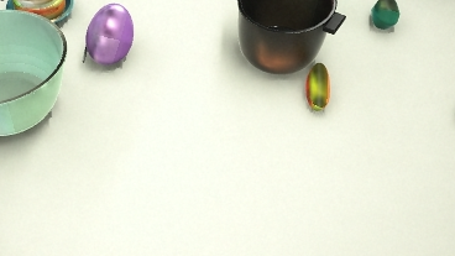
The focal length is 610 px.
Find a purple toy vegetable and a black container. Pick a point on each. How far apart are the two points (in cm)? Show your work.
Purple toy vegetable: pixel (105, 35), depth ≈ 74.4 cm
Black container: pixel (307, 12), depth ≈ 79.5 cm
Offset in the image plane ≈ 26.2 cm
Depth offset = 79.5 - 74.4 = 5.1 cm
Straight-line distance = √(offset in the image plane² + depth offset²) = √(26.2² + 5.1²) = 26.7 cm
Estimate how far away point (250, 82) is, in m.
0.754
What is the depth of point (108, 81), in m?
0.763
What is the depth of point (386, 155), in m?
0.668
